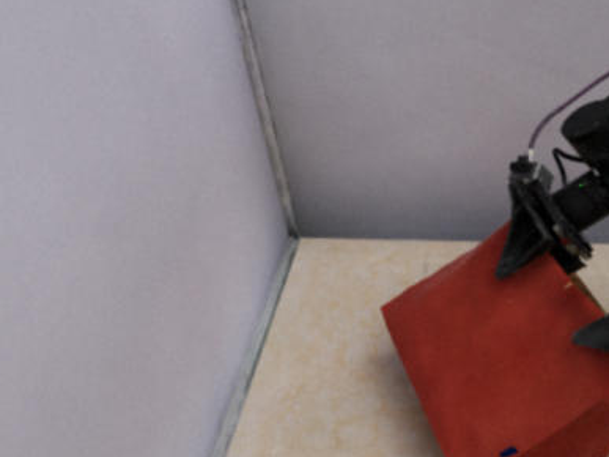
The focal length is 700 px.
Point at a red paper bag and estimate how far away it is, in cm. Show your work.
Location: (515, 385)
Endpoints: (433, 428), (599, 305)
Size in pixels = √((599 - 433)² + (428 - 305)²) = 207 px
Physical size ≈ 24.7 cm
Depth = focal length · physical size / size in pixels = 700 · 24.7 / 207 = 83.5 cm
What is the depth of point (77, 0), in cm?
78.5
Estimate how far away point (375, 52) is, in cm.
117.6
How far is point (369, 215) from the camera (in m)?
1.40
